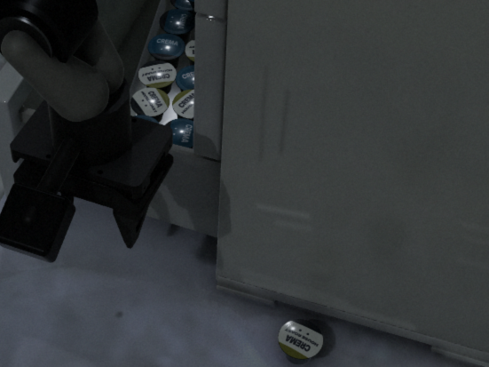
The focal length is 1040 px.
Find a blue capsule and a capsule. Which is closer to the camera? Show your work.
Blue capsule: pixel (165, 46), depth: about 107.9 cm
Capsule: pixel (305, 338), depth: about 89.5 cm
Comparison: 89.5 < 107.9
Answer: capsule
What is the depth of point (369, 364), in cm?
91.1
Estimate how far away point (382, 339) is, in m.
0.928
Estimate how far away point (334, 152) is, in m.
0.768
